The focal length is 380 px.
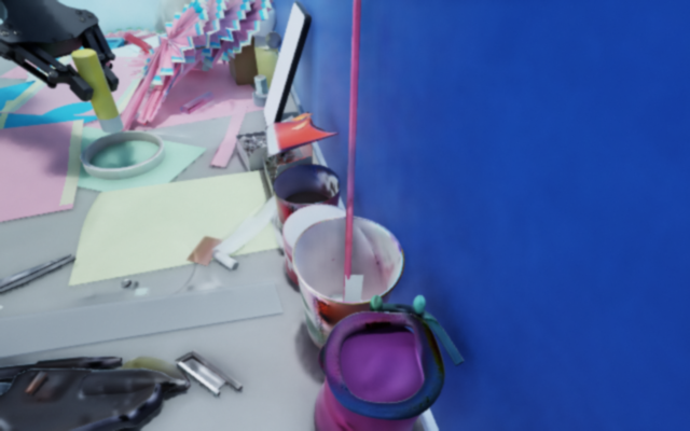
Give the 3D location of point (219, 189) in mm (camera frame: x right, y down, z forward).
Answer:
(-137, -29, 418)

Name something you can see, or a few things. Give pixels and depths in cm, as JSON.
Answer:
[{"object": "translucent grey strip", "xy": [133, 322], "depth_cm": 29.2}, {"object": "small open cup", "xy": [326, 190], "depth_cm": 40.1}, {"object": "paper fan", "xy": [160, 58], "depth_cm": 52.5}, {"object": "yellow glue stick", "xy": [110, 120], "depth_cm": 39.3}, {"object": "yellow paper sheet", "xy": [121, 237], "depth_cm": 35.7}, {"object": "purple cup", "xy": [364, 386], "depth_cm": 18.5}]

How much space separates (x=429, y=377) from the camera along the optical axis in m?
0.181

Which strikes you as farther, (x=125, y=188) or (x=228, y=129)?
(x=228, y=129)

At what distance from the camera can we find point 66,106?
0.533 metres

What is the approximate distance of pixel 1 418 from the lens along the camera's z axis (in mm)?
226

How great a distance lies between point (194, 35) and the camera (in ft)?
1.669

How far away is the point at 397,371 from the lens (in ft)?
0.629

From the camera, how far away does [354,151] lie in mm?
260

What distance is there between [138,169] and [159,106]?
128 millimetres

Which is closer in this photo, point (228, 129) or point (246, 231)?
point (246, 231)

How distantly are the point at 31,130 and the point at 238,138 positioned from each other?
0.859 ft

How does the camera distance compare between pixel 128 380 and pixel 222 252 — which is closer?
pixel 128 380

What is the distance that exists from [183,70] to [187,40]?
2.45 inches

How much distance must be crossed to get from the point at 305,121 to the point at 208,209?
0.138m

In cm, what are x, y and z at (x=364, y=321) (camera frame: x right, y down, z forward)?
(1.1, 5.6, 20.3)

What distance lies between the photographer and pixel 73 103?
53.9cm

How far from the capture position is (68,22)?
0.369m
